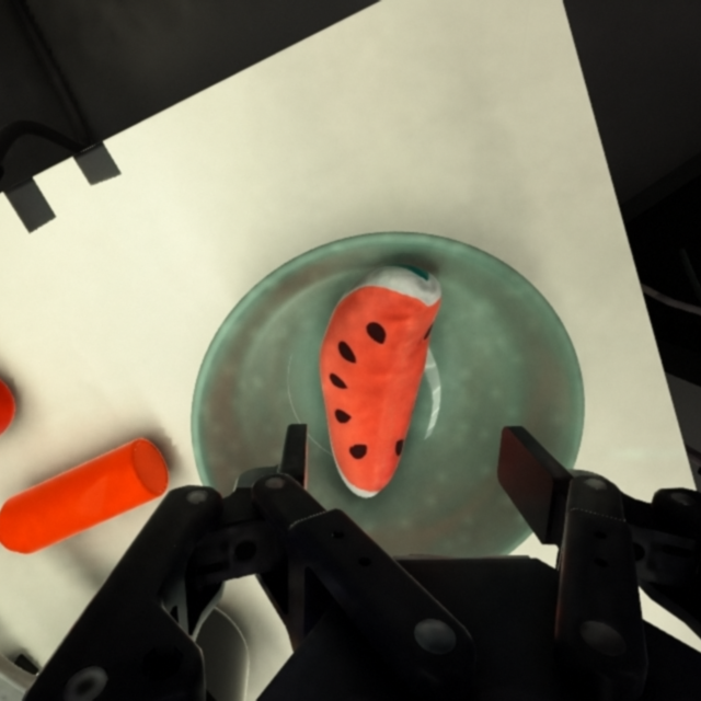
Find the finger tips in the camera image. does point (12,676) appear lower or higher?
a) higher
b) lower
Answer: b) lower
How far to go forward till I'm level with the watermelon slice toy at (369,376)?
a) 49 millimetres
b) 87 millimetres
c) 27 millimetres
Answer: a) 49 millimetres
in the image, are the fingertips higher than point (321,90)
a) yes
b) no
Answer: b) no
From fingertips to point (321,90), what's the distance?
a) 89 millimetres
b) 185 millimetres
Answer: b) 185 millimetres
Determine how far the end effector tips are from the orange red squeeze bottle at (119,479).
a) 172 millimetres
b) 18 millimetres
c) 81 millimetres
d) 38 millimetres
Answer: a) 172 millimetres
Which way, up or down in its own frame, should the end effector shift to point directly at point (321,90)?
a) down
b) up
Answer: b) up
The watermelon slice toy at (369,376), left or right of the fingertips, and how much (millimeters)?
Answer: Left by 7 millimetres
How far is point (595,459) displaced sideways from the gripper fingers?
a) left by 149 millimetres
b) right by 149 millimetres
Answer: b) right by 149 millimetres
